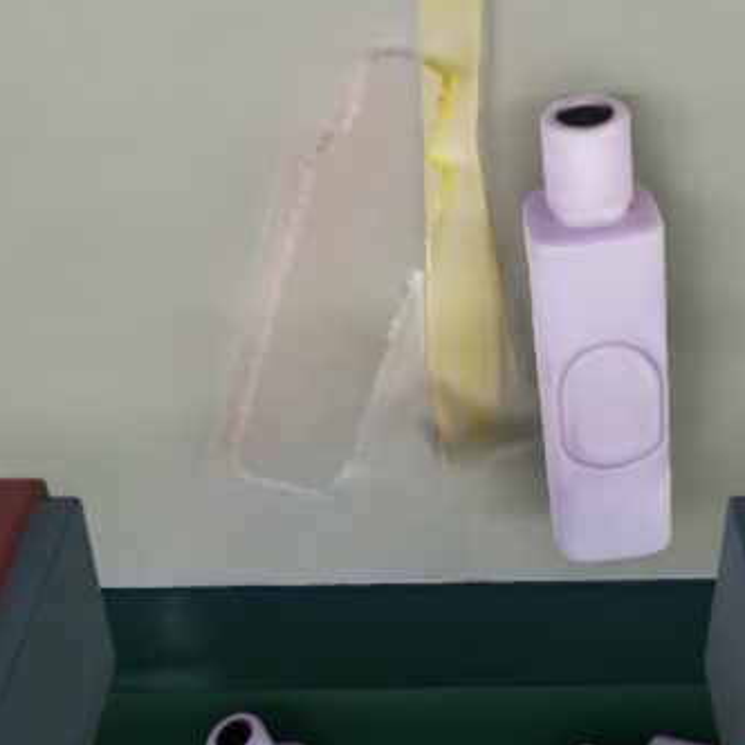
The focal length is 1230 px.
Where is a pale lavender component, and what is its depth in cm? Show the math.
Position in the image: (589, 328)
Opposite edges: (534, 333), (666, 321)
Apparent size = √((666 − 534)² + (333 − 321)²) = 133 px
Actual size ≈ 1.4 cm
Depth = focal length × actual size / apparent size = 1230 × 1.4 / 133 = 12.9 cm
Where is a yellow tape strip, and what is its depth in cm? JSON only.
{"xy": [467, 407], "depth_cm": 15.0}
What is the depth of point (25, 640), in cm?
8.2
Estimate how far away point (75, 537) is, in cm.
9.3
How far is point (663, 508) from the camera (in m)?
0.143
